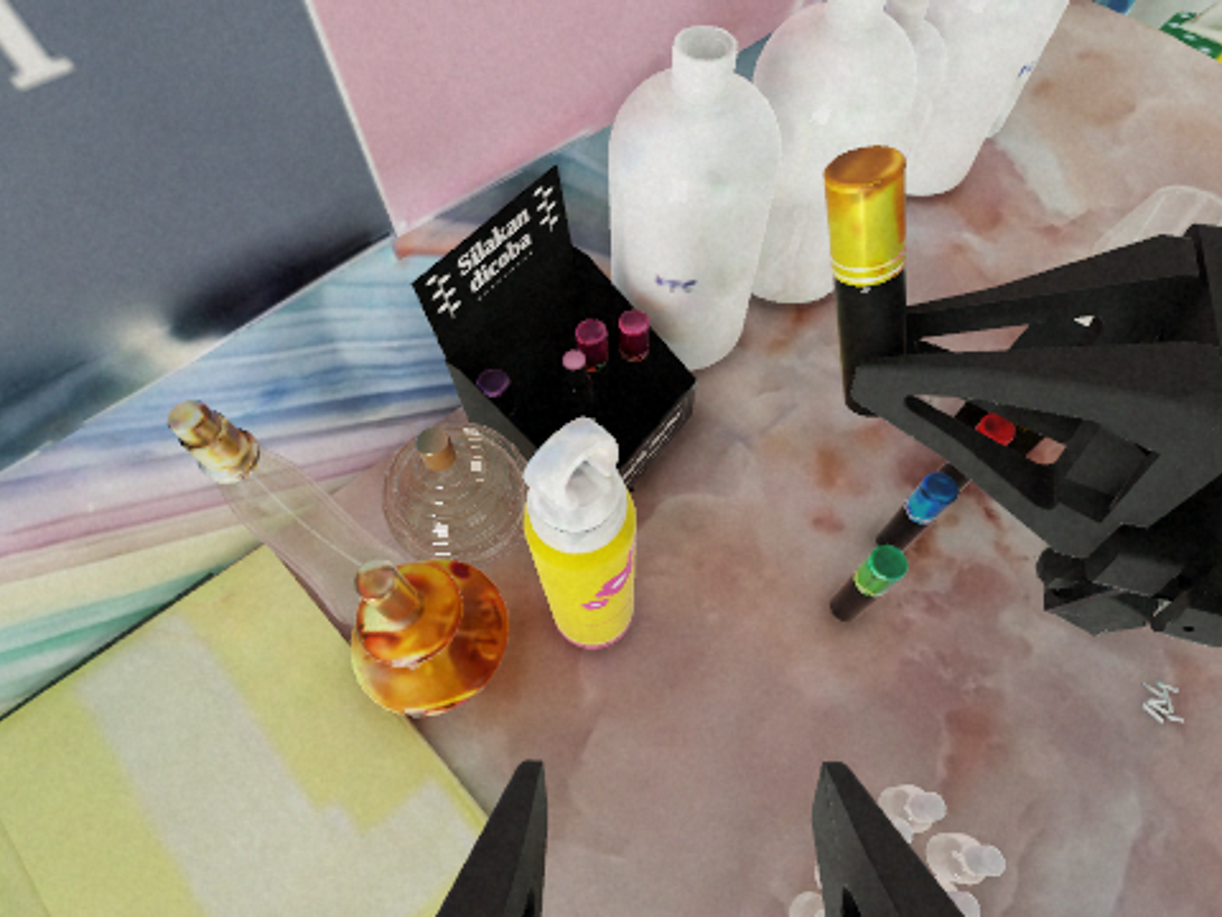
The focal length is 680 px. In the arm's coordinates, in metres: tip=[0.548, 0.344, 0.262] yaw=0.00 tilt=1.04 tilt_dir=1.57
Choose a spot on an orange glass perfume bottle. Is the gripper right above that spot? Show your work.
Orange glass perfume bottle: at (400, 655)
Going straight down, the gripper lands at: (642, 814)
Error right in the image ~ -0.110 m
Error up in the image ~ 0.061 m
Image right, in the arm's axes = (cos(yaw), sin(yaw)) = (cos(0.00), sin(0.00)) = (1.000, 0.000)
Image up, in the arm's axes = (-sin(yaw), cos(yaw)) = (0.000, 1.000)
Move = error right * image right + error up * image up = -0.110 * (1.000, 0.000) + 0.061 * (0.000, 1.000) = (-0.110, 0.061) m
New position = tip + move = (0.548, 0.344) + (-0.110, 0.061) = (0.438, 0.405) m
Distance to move = sqrt((-0.110)**2 + 0.061**2) = 0.126 m
Lined up (within 0.02 m)? 0.126 >= 0.02, so no
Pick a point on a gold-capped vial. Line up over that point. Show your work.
Gold-capped vial: at (869, 263)
Going straight down, the gripper lands at: (642, 814)
Error right in the image ~ 0.052 m
Error up in the image ~ 0.118 m
Image right, in the arm's axes = (cos(yaw), sin(yaw)) = (cos(0.00), sin(0.00)) = (1.000, 0.000)
Image up, in the arm's axes = (-sin(yaw), cos(yaw)) = (0.000, 1.000)
Move = error right * image right + error up * image up = 0.052 * (1.000, 0.000) + 0.118 * (0.000, 1.000) = (0.052, 0.118) m
New position = tip + move = (0.548, 0.344) + (0.052, 0.118) = (0.600, 0.462) m
Distance to move = sqrt(0.052**2 + 0.118**2) = 0.129 m
Already lined up (within 0.02 m)? 0.129 >= 0.02, so no
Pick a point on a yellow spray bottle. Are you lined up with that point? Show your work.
Yellow spray bottle: at (602, 576)
Going straight down, the gripper lands at: (642, 814)
Error right in the image ~ -0.019 m
Error up in the image ~ 0.086 m
Image right, in the arm's axes = (cos(yaw), sin(yaw)) = (cos(0.00), sin(0.00)) = (1.000, 0.000)
Image up, in the arm's axes = (-sin(yaw), cos(yaw)) = (0.000, 1.000)
Move = error right * image right + error up * image up = -0.019 * (1.000, 0.000) + 0.086 * (0.000, 1.000) = (-0.019, 0.086) m
New position = tip + move = (0.548, 0.344) + (-0.019, 0.086) = (0.529, 0.430) m
Distance to move = sqrt((-0.019)**2 + 0.086**2) = 0.088 m
Lined up (within 0.02 m)? 0.088 >= 0.02, so no
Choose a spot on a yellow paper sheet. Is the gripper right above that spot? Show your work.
Yellow paper sheet: at (1, 849)
Going straight down, the gripper lands at: (642, 814)
Error right in the image ~ -0.322 m
Error up in the image ~ -0.017 m
Image right, in the arm's axes = (cos(yaw), sin(yaw)) = (cos(0.00), sin(0.00)) = (1.000, 0.000)
Image up, in the arm's axes = (-sin(yaw), cos(yaw)) = (0.000, 1.000)
Move = error right * image right + error up * image up = -0.322 * (1.000, 0.000) + (-0.017) * (0.000, 1.000) = (-0.322, -0.017) m
New position = tip + move = (0.548, 0.344) + (-0.322, -0.017) = (0.226, 0.327) m
Distance to move = sqrt((-0.322)**2 + (-0.017)**2) = 0.322 m
Lined up (within 0.02 m)? 0.322 >= 0.02, so no
